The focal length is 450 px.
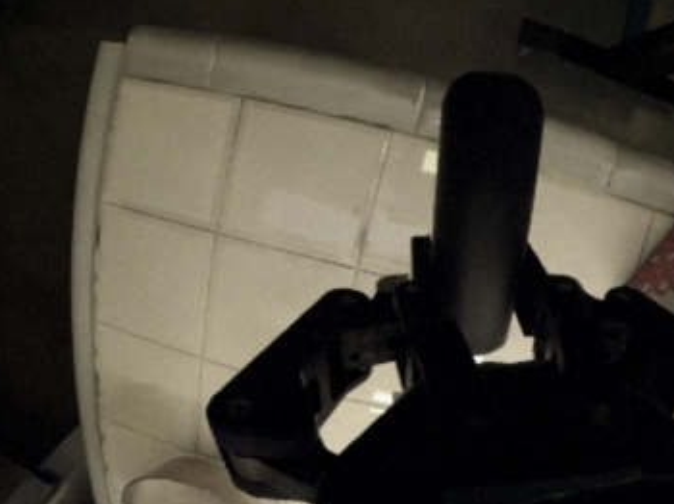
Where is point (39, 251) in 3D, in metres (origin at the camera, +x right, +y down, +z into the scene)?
(-1.123, 0.004, 1.429)

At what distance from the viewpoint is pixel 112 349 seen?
375 millimetres

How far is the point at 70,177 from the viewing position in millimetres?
1344

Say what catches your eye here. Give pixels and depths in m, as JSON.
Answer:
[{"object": "black handled cake server", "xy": [499, 152], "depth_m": 0.117}]

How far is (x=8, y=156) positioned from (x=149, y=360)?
1.535 metres

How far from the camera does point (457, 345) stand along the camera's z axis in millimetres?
95

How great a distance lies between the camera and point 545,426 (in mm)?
78

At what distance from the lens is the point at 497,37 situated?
42.89 inches

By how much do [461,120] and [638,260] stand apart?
0.281 metres

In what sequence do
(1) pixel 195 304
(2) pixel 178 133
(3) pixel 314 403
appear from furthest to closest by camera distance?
(1) pixel 195 304
(2) pixel 178 133
(3) pixel 314 403

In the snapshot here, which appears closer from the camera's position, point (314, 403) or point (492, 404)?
point (492, 404)

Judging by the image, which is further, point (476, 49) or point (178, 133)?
point (476, 49)

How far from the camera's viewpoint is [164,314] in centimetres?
35.8

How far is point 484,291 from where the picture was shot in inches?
5.60

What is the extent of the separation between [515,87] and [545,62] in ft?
3.998

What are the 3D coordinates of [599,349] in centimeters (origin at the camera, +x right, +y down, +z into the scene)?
(5.9, 2.3, 8.7)

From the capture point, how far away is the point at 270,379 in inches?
3.72

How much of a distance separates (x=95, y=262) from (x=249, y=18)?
1053 millimetres
